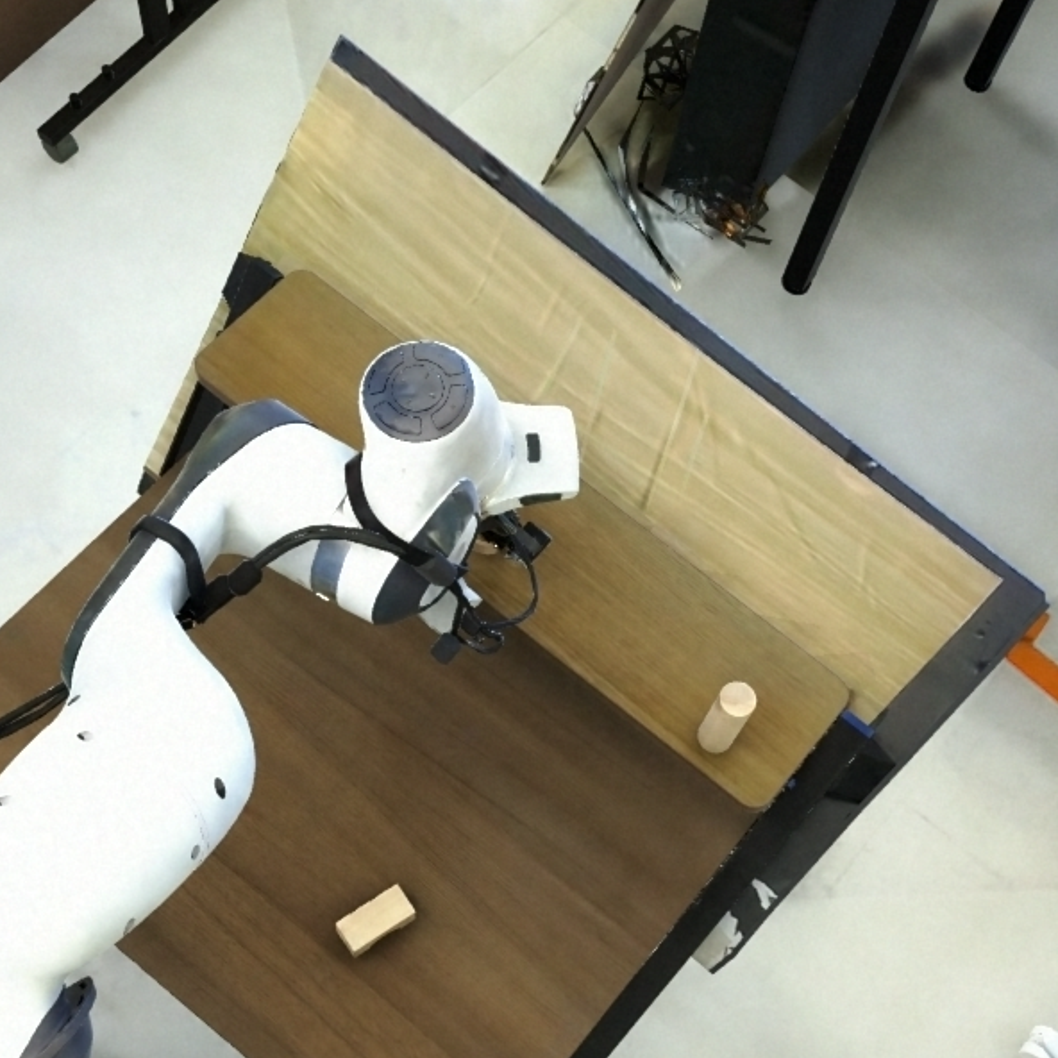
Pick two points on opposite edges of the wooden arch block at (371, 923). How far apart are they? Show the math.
Physical span ~ 6.3 cm
Opposite edges: (343, 941), (407, 900)
Span in the image = sqrt((407 - 343)**2 + (941 - 900)**2) = 76 px
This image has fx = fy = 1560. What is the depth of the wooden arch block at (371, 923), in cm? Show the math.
Depth = focal length * physical span / span in the image = 1560 * 6.3 / 76 = 129.3 cm
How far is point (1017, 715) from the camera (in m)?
2.275
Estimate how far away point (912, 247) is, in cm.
255.0
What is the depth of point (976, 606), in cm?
127.8
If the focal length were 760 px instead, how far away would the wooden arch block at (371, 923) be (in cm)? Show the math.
Depth = focal length * physical span / span in the image = 760 * 6.3 / 76 = 63.0 cm
